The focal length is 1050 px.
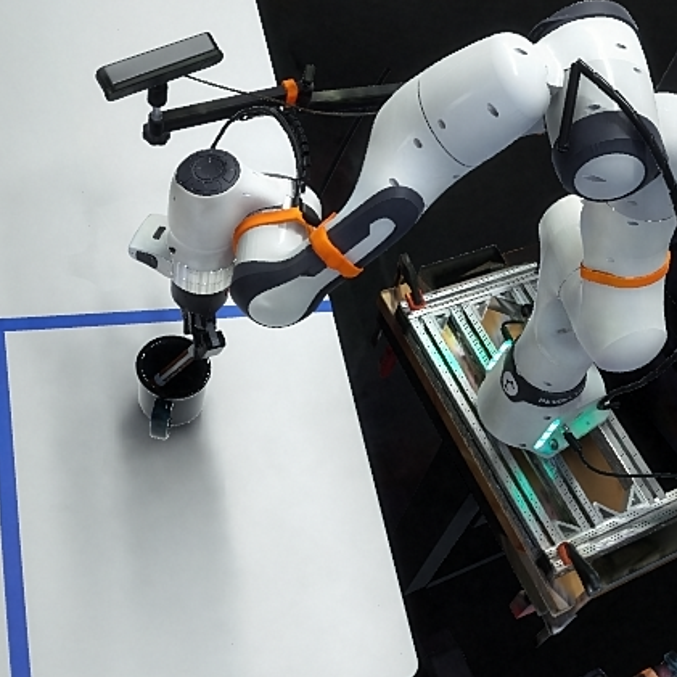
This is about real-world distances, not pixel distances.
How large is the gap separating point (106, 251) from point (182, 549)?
0.513 m

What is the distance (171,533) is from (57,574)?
0.159 m

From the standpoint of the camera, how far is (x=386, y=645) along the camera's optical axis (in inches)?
55.21

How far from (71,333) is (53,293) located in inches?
3.02

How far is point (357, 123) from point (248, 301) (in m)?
1.885

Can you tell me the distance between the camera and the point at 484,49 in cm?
104.0

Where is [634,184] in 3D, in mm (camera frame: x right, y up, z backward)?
(291, 151, -1036)

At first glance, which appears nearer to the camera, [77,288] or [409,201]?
[409,201]

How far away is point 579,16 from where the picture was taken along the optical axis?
1.080 m

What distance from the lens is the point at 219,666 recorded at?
4.428ft

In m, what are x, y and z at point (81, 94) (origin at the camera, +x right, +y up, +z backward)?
(-0.434, 0.410, -1.852)

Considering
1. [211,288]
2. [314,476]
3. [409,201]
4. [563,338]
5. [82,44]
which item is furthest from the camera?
[82,44]

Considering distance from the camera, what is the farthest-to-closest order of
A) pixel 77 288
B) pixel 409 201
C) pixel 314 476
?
pixel 77 288 → pixel 314 476 → pixel 409 201

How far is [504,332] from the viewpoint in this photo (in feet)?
5.436

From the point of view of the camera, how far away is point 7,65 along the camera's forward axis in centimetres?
185.7

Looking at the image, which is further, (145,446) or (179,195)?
(145,446)

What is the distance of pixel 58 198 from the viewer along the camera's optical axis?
1.722 metres

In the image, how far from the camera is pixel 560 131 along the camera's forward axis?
1023 mm

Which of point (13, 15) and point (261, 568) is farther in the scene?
point (13, 15)

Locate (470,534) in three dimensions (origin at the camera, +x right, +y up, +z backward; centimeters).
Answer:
(28.4, -42.2, -221.8)

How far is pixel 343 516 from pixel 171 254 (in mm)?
466

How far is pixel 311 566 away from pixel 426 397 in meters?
0.424

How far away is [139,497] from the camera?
146.3 centimetres
